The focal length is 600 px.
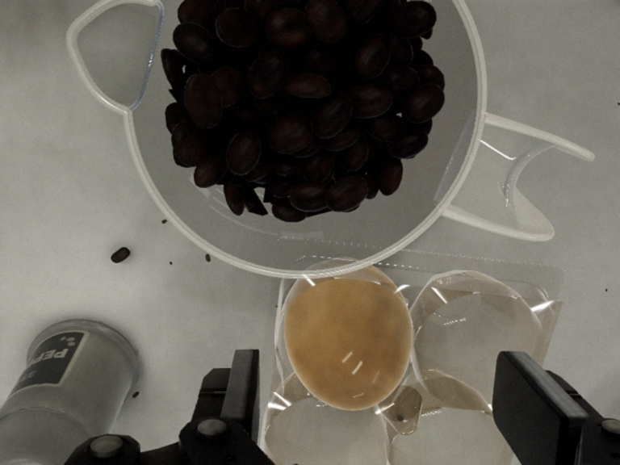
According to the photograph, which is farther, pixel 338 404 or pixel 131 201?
pixel 131 201

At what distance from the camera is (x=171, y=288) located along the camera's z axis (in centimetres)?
24.6

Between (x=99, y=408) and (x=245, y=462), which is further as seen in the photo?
(x=99, y=408)

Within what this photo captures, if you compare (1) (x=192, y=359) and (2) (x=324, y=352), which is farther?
(1) (x=192, y=359)

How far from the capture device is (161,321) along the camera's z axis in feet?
0.825

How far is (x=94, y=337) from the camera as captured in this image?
24.3cm

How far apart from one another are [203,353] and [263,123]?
0.425 ft

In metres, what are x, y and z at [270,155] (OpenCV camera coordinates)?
(-0.010, -0.021, 0.161)

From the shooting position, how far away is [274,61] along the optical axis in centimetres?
14.2

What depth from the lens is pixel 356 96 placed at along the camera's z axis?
15.1 cm

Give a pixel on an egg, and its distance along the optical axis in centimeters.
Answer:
(351, 337), 18.7 centimeters

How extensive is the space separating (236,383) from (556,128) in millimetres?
162

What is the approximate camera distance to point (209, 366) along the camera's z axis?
0.856 feet

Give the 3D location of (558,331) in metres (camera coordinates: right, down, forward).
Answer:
(0.109, 0.043, 0.264)

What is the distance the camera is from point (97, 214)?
0.762 ft

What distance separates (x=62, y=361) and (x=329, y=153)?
0.443 feet

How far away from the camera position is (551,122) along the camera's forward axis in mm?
229

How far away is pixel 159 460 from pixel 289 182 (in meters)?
0.081
